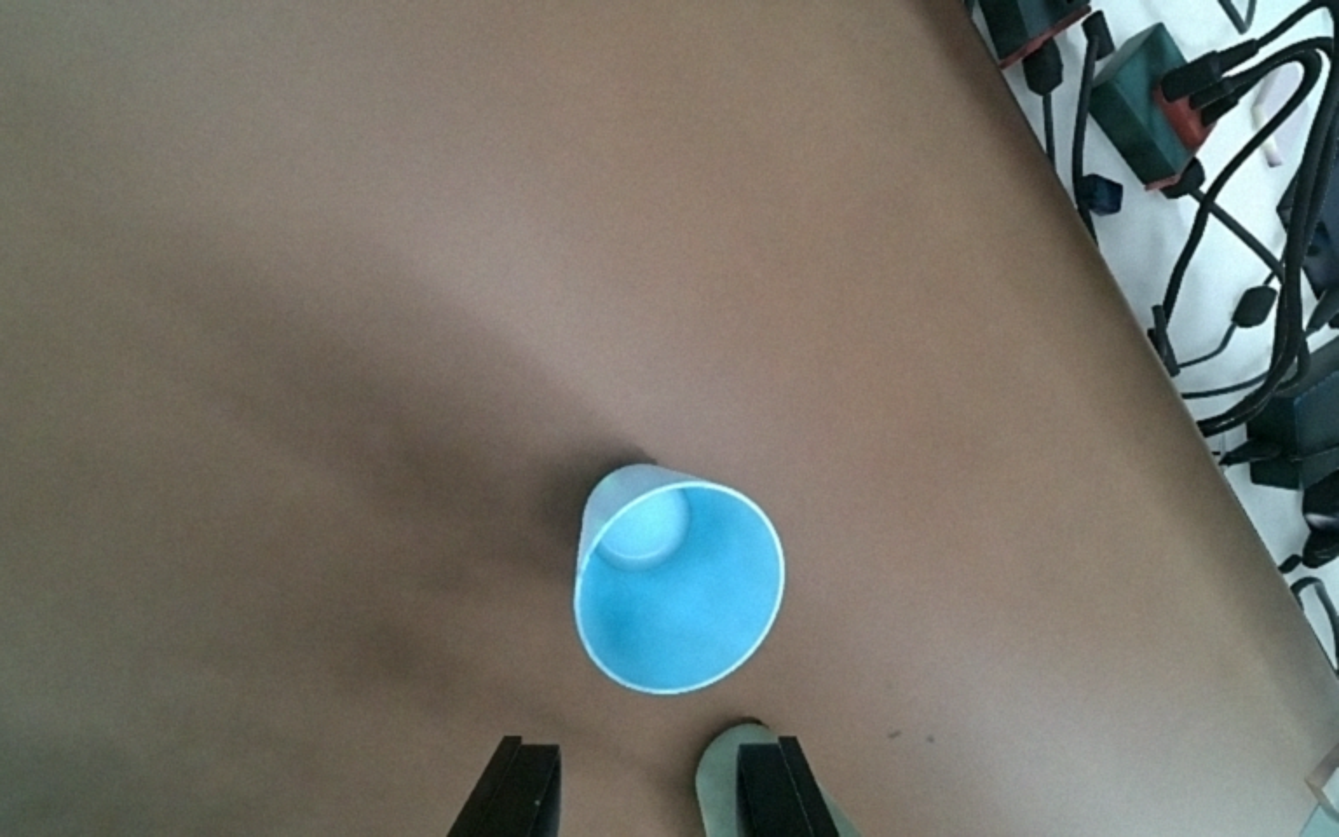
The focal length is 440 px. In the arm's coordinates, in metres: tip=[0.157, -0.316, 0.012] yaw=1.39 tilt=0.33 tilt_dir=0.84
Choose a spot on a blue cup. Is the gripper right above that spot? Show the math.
Blue cup: at (686, 562)
Spot straight below the gripper: (617, 650)
Offset right in the picture ≈ 0.043 m
Offset up in the picture ≈ 0.007 m
Picture right, in the arm's axes = (cos(yaw), sin(yaw)) = (cos(1.39), sin(1.39)) = (0.180, 0.984)
Picture up, in the arm's axes = (-sin(yaw), cos(yaw)) = (-0.984, 0.180)
Move = offset right * picture right + offset up * picture up = 0.043 * (0.180, 0.984) + 0.007 * (-0.984, 0.180) = (0.001, 0.044) m
New position = tip + move = (0.157, -0.316) + (0.001, 0.044) = (0.158, -0.272) m
Distance to move = sqrt(0.001^2 + 0.044^2) = 0.044 m
Lined up (within 0.02 m)? 0.044 >= 0.02, so no
